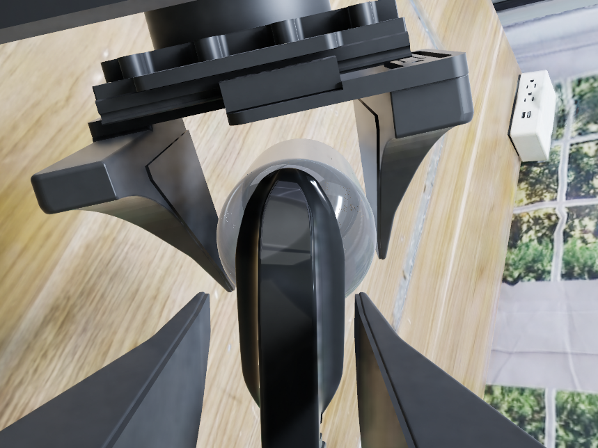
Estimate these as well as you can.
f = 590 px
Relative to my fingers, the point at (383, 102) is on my right.
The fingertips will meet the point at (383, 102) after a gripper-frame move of 3 cm right, 5 cm up and 2 cm forward.
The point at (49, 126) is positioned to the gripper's left.
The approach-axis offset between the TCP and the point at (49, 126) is 18 cm.
